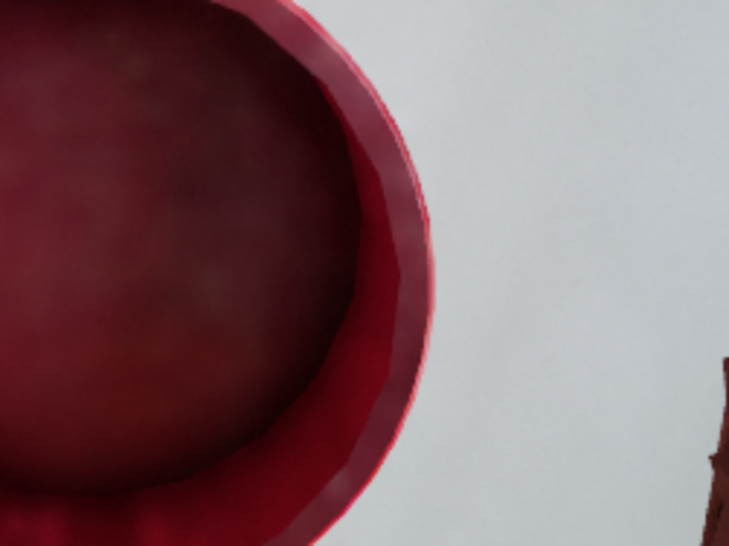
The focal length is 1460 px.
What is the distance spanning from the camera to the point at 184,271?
0.096 meters

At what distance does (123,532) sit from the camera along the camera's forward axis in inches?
3.69

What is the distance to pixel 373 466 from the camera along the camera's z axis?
0.279ft

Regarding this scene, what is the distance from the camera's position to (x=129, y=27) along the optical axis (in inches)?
3.60

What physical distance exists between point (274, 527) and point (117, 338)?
18mm

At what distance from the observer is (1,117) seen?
92 millimetres

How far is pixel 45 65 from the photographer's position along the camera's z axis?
91mm

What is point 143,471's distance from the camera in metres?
0.099

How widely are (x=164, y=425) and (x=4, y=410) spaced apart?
0.036 feet

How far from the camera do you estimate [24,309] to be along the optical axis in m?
0.095

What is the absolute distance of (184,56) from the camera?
0.092 m

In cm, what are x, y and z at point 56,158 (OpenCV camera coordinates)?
(-2.0, -0.7, 9.3)

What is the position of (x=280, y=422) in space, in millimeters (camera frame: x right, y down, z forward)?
(-6, 10, 99)

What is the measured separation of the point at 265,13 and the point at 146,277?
2.5 centimetres

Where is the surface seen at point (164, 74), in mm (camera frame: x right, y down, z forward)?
(-13, -13, 93)
